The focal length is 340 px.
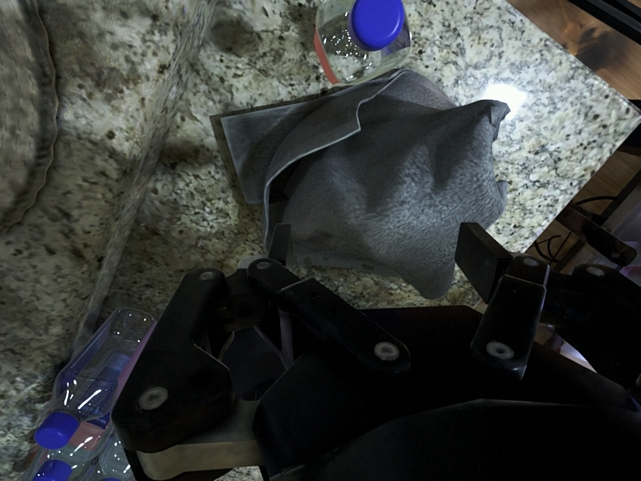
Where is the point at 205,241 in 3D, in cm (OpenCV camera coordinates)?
(-15.1, 0.1, 44.0)

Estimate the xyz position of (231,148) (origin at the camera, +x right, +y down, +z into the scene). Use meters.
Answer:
(-0.096, -0.100, 0.366)

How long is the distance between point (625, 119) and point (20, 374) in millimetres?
747

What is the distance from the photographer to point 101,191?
0.292 m

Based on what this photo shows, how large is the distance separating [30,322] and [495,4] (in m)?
0.574

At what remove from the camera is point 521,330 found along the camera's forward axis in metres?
0.081

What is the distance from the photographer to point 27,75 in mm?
251

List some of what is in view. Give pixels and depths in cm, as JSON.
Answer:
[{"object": "grey towel", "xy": [333, 182], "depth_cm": 27.6}]

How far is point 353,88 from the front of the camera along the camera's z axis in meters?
0.350

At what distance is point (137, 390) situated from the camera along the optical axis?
0.233ft

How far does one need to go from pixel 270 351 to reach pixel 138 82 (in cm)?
31.5

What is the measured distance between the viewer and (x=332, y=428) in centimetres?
6.5

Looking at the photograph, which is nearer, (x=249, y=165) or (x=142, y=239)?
(x=249, y=165)

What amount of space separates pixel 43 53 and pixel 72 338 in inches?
11.06

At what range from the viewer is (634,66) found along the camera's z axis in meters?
1.147

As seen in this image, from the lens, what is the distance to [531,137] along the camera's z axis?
39.7 cm

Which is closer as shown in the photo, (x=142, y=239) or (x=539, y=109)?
(x=539, y=109)

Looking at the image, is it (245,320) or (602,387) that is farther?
(245,320)
